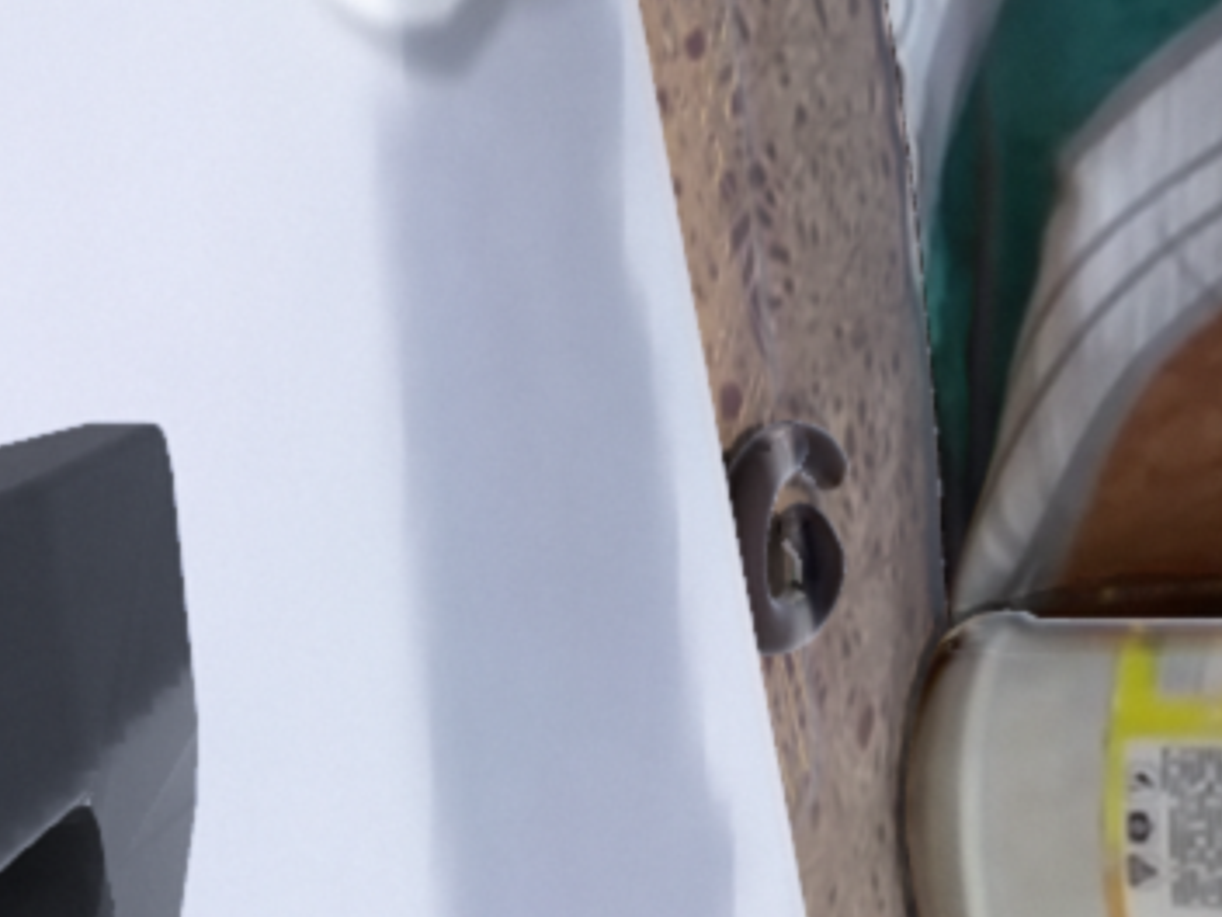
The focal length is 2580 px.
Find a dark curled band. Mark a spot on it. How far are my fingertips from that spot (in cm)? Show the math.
Where the fingertips would meet: pixel (794, 595), depth ≈ 9.0 cm
Dark curled band: pixel (796, 606), depth ≈ 48.4 cm
Forward = object depth − fingertip depth = 48.4 − 9.0 = 39.4 cm
Right of the fingertips ≈ 2.0 cm
Down from the fingertips ≈ 2.0 cm
Straight-line distance = √(forward² + right² + down²) = √(39.4² + 2.0² + 2.0²) = 39.5 cm
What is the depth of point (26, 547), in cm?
6.8
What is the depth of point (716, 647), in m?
0.345
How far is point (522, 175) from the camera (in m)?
0.321
